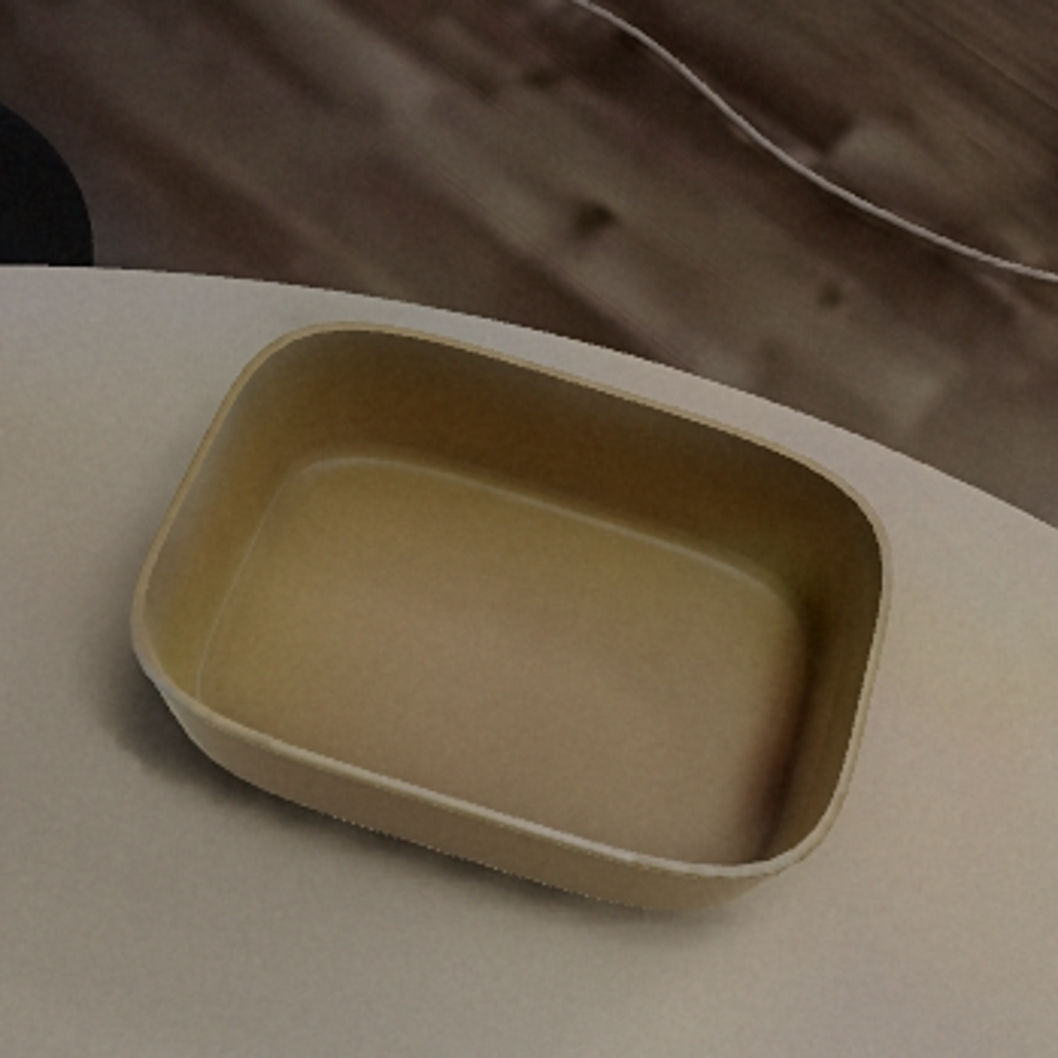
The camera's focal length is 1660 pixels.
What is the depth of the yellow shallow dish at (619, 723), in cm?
39.3
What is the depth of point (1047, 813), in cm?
43.1
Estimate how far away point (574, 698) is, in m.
0.425
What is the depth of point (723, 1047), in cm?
39.0
